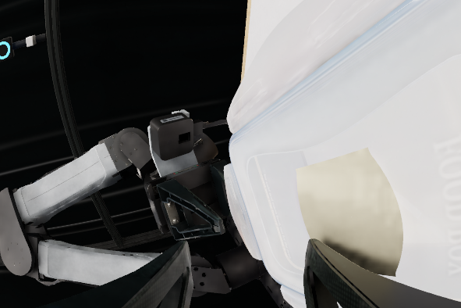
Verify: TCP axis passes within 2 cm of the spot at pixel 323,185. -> No.
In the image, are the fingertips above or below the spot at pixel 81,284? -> Above.
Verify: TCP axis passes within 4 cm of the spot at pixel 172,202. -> No.
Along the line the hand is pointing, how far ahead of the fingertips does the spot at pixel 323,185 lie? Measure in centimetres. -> 0.6 cm.
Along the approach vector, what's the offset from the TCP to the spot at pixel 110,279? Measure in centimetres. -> 9.1 cm.
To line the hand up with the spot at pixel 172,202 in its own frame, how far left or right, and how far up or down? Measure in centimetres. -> Left: 7.3 cm, down: 4.8 cm.
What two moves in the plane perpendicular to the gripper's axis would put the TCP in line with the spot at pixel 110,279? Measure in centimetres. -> Left: 17.8 cm, down: 17.5 cm.
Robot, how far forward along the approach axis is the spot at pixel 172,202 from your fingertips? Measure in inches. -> 4.6 in.
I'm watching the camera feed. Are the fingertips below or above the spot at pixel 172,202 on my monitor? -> Below.
